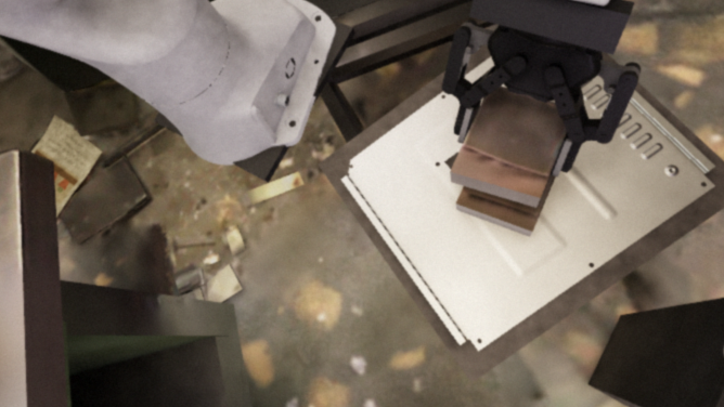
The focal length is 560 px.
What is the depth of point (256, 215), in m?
1.29
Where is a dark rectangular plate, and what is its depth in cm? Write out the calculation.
Pixel: (113, 192)
Edge pixels: (65, 223), (137, 177)
Apparent span = √((137 - 65)² + (223 - 177)²) = 85 px
True span ≈ 22.4 cm
Distance = focal length × true span / apparent span = 560 × 22.4 / 85 = 147.6 cm
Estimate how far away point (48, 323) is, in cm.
44.2
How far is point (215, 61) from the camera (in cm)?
50.3
